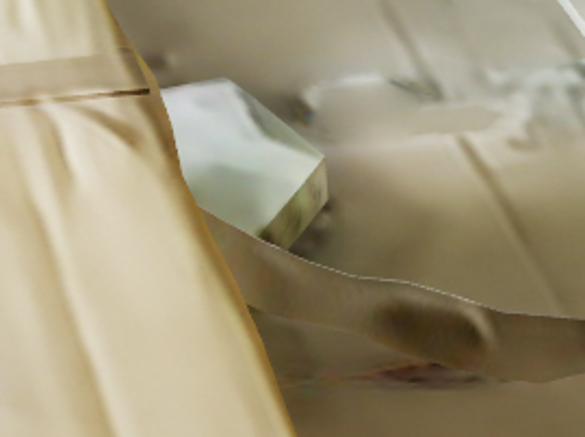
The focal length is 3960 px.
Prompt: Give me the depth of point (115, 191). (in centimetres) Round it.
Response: 45 centimetres, roughly.

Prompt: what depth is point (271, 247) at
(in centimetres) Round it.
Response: Approximately 54 centimetres.

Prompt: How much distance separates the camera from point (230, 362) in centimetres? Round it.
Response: The camera is 42 centimetres from point (230, 362).

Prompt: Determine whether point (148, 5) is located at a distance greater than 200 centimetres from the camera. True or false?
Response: False.

